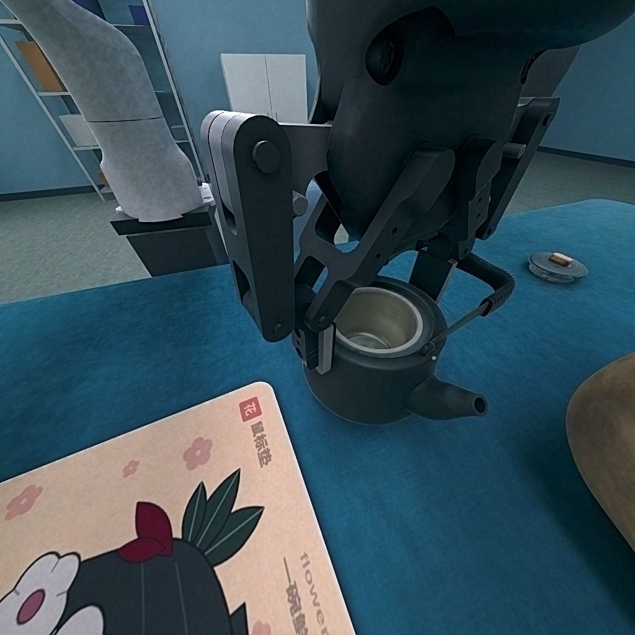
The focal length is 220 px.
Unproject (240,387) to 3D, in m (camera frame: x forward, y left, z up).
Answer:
(0.200, 0.069, -0.062)

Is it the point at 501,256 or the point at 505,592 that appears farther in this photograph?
the point at 501,256

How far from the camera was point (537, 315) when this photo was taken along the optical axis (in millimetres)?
256

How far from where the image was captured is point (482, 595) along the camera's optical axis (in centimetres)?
11.6

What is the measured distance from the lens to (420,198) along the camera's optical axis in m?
0.065

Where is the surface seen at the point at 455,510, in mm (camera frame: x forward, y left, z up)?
(139, -85, -120)

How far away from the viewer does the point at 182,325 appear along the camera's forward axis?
0.255 m

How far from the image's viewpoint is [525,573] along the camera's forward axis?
0.121m

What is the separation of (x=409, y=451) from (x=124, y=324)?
1.038 feet

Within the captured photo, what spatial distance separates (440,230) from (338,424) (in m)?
0.150

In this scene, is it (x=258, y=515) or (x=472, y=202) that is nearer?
(x=472, y=202)

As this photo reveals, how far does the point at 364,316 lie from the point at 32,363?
0.325 meters

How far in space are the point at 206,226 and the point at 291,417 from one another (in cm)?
44.1

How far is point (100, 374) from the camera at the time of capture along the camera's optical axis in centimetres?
21.2

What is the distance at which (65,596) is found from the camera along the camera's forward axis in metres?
0.116

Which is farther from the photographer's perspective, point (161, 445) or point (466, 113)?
point (161, 445)

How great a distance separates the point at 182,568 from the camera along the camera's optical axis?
0.122 meters
